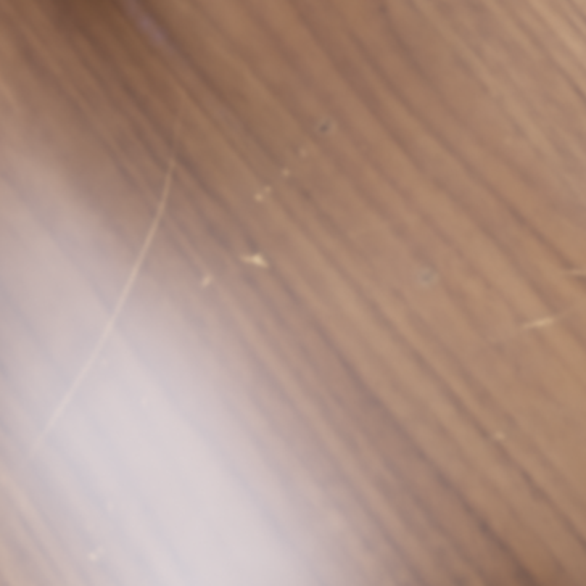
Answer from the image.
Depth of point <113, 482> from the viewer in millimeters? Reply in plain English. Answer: It's 174 millimeters away.
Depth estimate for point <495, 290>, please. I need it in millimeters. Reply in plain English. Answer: Estimated at 179 millimeters.
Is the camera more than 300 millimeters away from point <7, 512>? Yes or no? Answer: no
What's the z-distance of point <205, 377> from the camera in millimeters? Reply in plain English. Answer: 180 millimeters, roughly.
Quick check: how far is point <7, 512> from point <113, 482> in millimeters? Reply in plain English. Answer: 23 millimeters
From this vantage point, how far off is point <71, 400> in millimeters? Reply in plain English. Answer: About 182 millimeters.
